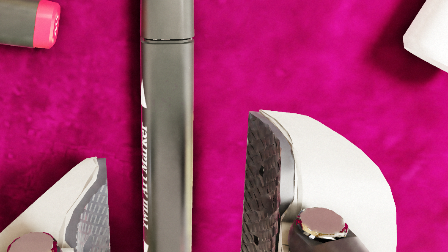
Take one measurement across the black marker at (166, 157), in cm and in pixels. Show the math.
True size ≈ 1.5 cm
Edges: (141, 157), (192, 157)
Apparent size = 192 − 141 = 51 px
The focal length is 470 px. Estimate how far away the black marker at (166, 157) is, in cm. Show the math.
Depth = focal length × true size ÷ apparent size = 470 × 1.5 ÷ 51 = 13.8 cm
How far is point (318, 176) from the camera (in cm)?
8.3
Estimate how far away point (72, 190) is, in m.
0.105
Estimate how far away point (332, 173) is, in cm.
8.3
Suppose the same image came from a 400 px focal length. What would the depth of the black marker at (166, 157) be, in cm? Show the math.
Depth = focal length × true size ÷ apparent size = 400 × 1.5 ÷ 51 = 11.8 cm
